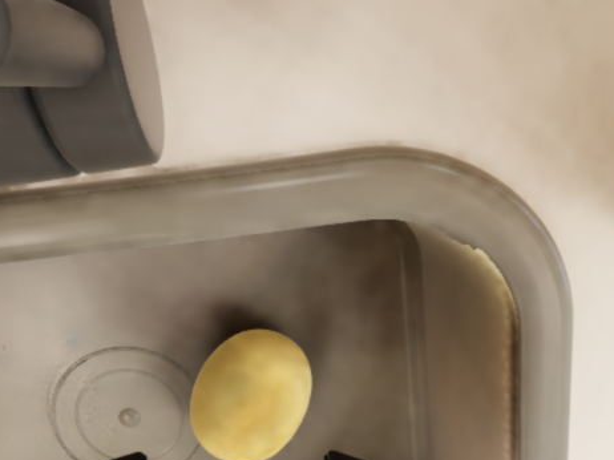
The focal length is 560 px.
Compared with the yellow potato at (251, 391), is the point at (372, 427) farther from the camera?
yes
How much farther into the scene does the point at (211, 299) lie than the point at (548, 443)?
5.2 centimetres
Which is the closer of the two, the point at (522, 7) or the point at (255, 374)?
the point at (522, 7)
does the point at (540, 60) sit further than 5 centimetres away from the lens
yes
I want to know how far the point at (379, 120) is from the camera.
11.6 centimetres
